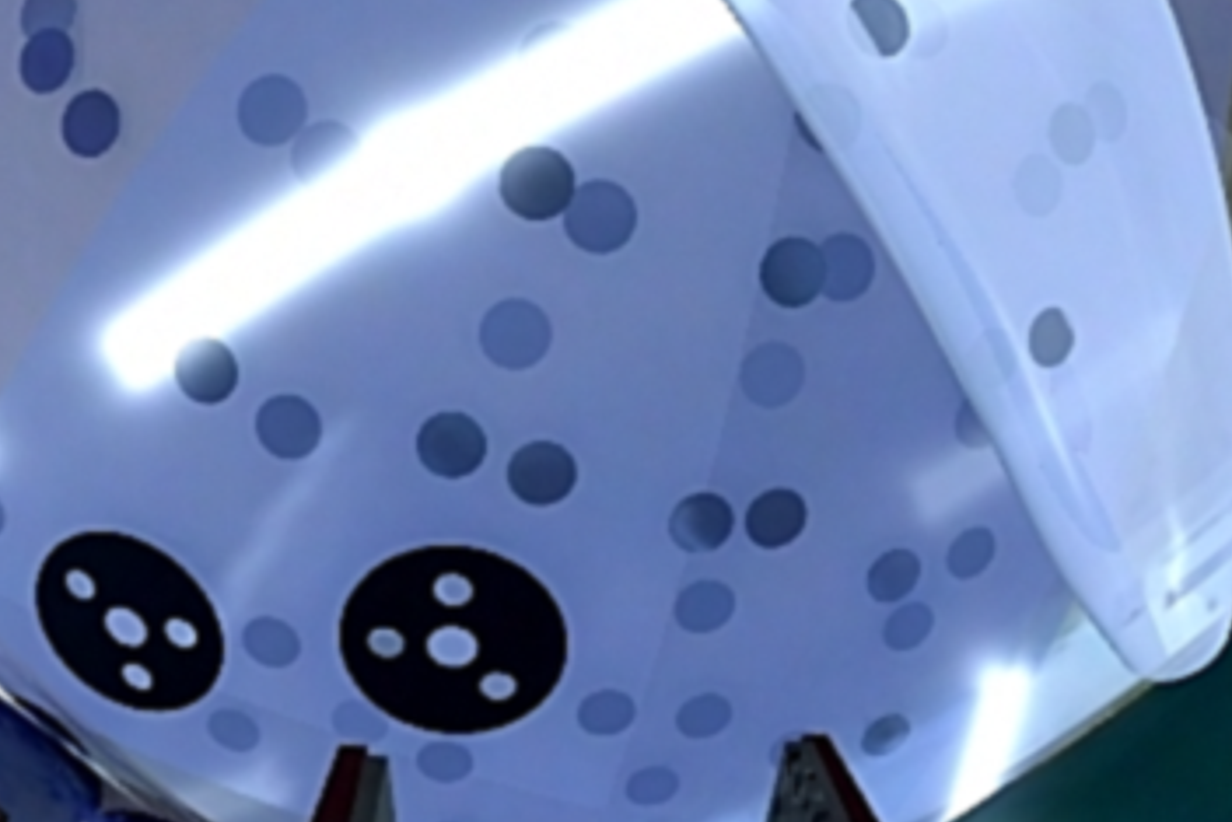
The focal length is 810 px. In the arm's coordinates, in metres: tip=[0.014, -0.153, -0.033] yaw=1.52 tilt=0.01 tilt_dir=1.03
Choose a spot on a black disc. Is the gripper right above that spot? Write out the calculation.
Black disc: at (421, 610)
Going straight down, the gripper lands at: (563, 600)
Offset right in the image ≈ -0.028 m
Offset up in the image ≈ -0.001 m
Image right, in the arm's axes = (cos(yaw), sin(yaw)) = (cos(1.52), sin(1.52)) = (0.051, 0.999)
Image up, in the arm's axes = (-sin(yaw), cos(yaw)) = (-0.999, 0.051)
Move = offset right * image right + offset up * image up = -0.028 * (0.051, 0.999) + (-0.001) * (-0.999, 0.051) = (0.000, -0.028) m
New position = tip + move = (0.014, -0.153) + (0.000, -0.028) = (0.014, -0.181) m
Length of the move = sqrt(0.000^2 + (-0.028)^2) = 0.028 m
Lined up (within 0.02 m)? 0.028 >= 0.02, so no
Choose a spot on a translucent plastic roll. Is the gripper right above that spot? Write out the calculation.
Translucent plastic roll: at (1027, 215)
Going straight down, the gripper lands at: (563, 600)
Offset right in the image ≈ 0.064 m
Offset up in the image ≈ 0.080 m
Image right, in the arm's axes = (cos(yaw), sin(yaw)) = (cos(1.52), sin(1.52)) = (0.051, 0.999)
Image up, in the arm's axes = (-sin(yaw), cos(yaw)) = (-0.999, 0.051)
Move = offset right * image right + offset up * image up = 0.064 * (0.051, 0.999) + 0.080 * (-0.999, 0.051) = (-0.077, 0.068) m
New position = tip + move = (0.014, -0.153) + (-0.077, 0.068) = (-0.063, -0.085) m
Length of the move = sqrt((-0.077)^2 + 0.068^2) = 0.103 m
Lined up (within 0.02 m)? 0.103 >= 0.02, so no
